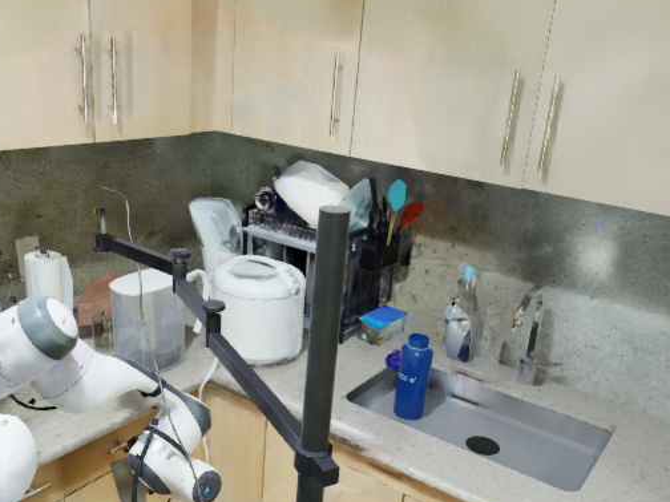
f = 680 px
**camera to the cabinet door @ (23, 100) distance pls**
4.9 ft.

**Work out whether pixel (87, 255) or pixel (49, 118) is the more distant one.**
Pixel (87, 255).

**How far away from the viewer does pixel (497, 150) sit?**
5.1 ft.

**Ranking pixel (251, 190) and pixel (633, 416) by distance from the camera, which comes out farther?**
Pixel (251, 190).

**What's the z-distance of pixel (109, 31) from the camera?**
5.4 ft.

